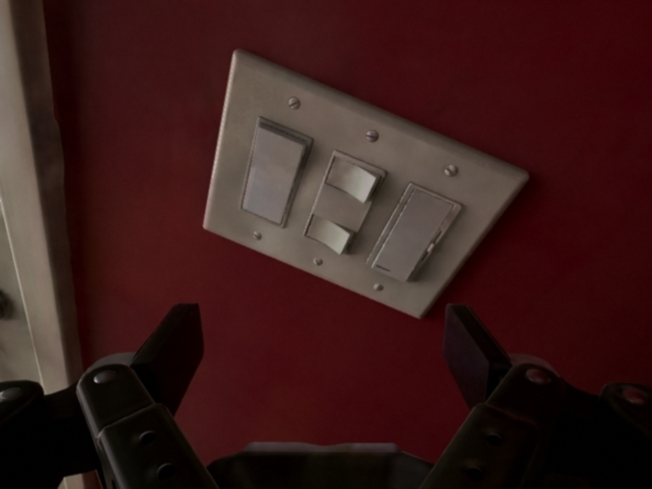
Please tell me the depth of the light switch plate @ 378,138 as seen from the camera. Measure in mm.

That's 208 mm.

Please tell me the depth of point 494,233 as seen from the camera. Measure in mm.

That's 232 mm.

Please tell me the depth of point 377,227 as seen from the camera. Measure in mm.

That's 240 mm.

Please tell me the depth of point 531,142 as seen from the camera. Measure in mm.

That's 199 mm.

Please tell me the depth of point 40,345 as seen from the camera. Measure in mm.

That's 398 mm.

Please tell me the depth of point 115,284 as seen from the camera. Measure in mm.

That's 344 mm.

